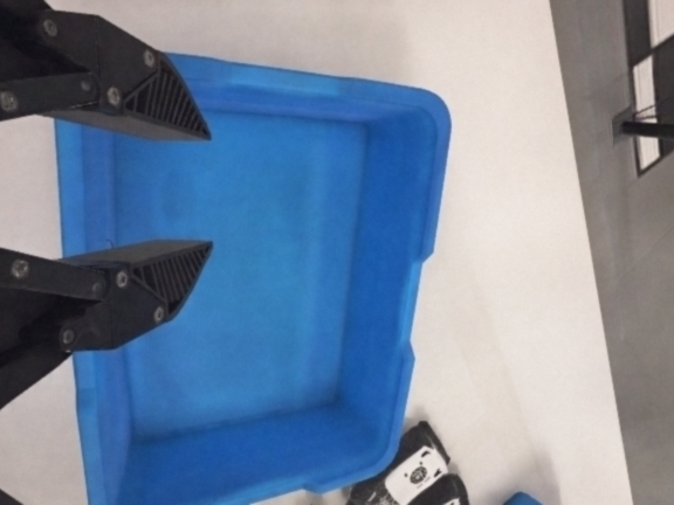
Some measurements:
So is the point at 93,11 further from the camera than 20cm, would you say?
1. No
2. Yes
2
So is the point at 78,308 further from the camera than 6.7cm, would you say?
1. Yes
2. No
1
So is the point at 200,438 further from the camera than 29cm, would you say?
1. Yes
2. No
1
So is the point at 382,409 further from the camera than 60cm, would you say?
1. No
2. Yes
1
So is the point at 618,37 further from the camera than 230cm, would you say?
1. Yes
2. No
2
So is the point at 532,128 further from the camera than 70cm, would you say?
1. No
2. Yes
1
